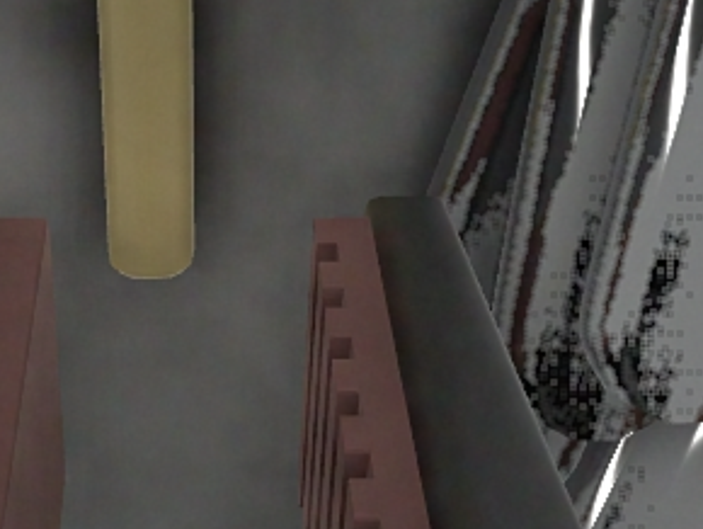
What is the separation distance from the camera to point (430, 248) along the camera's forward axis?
74 mm

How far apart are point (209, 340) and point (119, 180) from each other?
2.0 cm

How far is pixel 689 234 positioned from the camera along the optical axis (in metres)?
0.092

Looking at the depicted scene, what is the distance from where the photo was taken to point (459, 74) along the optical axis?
0.334 ft

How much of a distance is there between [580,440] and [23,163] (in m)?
0.045

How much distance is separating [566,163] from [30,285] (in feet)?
0.124

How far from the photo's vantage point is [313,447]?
0.078m

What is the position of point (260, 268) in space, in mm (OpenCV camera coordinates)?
(-7, 0, 108)

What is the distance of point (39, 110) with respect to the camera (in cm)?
10.0

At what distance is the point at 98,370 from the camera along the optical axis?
11.2 centimetres

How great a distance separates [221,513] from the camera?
12.1 cm

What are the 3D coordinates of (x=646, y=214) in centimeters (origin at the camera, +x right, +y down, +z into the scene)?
(1.8, -0.3, 9.1)

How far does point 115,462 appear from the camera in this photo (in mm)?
117
